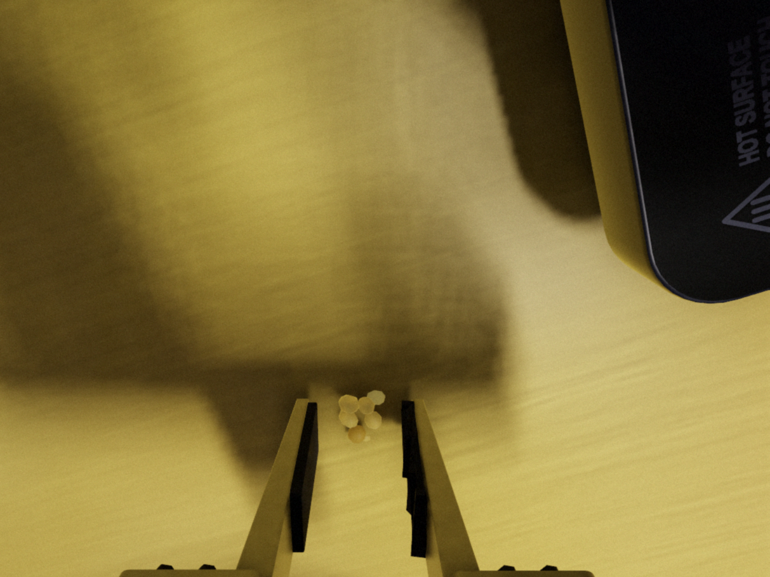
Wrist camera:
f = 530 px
Required end-effector translation to the spot at pixel (593, 544), in centimeters? -> That's 9.5 centimetres right, 6.4 centimetres down and 1.6 centimetres forward.
What planar nudge makes the fingers point straight at the spot at pixel (451, 446), in centimeters? -> Shift it 3.4 centimetres right and 1.7 centimetres down.
Estimate depth: the spot at pixel (451, 446). In centimeters, please. -> Estimated at 19.9 centimetres.
What lateral offset separates the spot at pixel (466, 84) from the gripper's fingertips, in centimeters? -> Roughly 3.1 centimetres right.
Estimate how much forward motion is left before the fingertips draw level with the spot at pixel (466, 84). In centimeters, please. -> 0.7 centimetres more.
